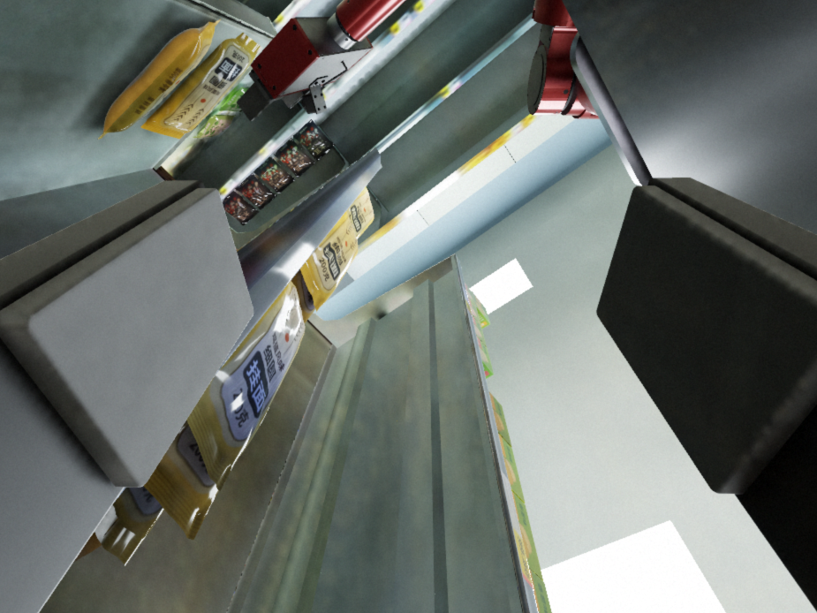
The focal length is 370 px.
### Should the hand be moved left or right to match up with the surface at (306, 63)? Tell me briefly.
Hmm, left.

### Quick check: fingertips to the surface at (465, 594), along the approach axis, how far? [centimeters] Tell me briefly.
Around 6.9 cm forward.

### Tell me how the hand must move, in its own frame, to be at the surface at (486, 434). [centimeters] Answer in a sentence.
Travel 7.1 cm to the right, 32.0 cm down and 19.2 cm forward.

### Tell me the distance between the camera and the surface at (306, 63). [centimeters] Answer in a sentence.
I'd say 41.5 cm.

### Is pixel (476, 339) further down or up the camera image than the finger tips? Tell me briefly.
In the camera image, pixel (476, 339) appears further down.

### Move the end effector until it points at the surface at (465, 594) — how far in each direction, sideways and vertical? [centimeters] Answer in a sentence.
The move is 4.0 cm to the right and 36.6 cm down.

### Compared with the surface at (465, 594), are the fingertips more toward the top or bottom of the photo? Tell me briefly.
The fingertips are closer to the top edge than the surface at (465, 594).

